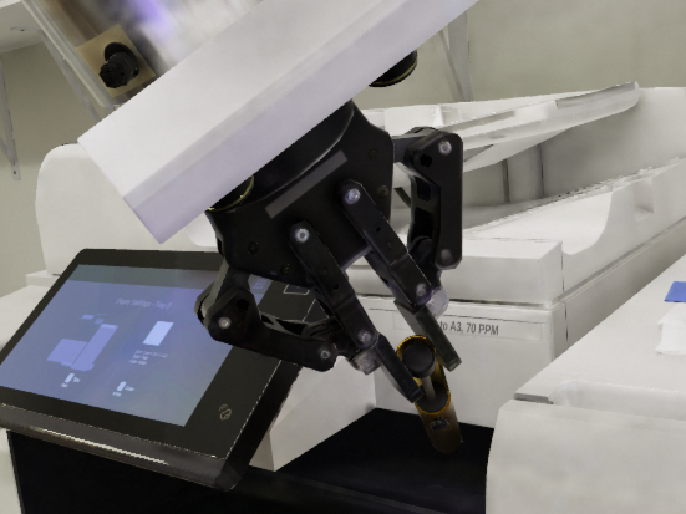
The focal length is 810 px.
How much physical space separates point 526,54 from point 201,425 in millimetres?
826

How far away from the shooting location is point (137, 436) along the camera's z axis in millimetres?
513

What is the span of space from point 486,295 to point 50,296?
0.371m

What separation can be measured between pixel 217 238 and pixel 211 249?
35.6cm

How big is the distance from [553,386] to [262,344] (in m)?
0.178

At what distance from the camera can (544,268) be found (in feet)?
1.717

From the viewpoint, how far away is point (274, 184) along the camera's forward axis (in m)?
0.293

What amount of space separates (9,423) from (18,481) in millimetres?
94

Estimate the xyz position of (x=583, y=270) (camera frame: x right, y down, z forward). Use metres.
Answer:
(0.166, 0.009, 0.574)

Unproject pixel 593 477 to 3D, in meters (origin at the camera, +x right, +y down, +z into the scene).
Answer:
(0.114, 0.101, 0.380)

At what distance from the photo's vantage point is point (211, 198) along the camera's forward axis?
0.223m

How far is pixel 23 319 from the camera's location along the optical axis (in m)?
0.722

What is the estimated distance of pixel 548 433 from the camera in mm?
401

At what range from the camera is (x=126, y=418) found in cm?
52.9

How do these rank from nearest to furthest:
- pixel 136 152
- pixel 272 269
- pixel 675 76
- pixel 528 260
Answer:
pixel 136 152, pixel 272 269, pixel 528 260, pixel 675 76

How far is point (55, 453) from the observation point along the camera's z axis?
0.679 meters

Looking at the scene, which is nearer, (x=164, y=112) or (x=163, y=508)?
(x=164, y=112)

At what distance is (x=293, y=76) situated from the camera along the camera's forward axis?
0.217m

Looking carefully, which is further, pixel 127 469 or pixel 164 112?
pixel 127 469

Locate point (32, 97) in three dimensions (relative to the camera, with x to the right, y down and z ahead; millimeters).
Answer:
(-705, -363, 1816)

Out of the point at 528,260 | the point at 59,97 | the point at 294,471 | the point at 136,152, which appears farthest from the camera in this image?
the point at 59,97

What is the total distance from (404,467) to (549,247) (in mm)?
248
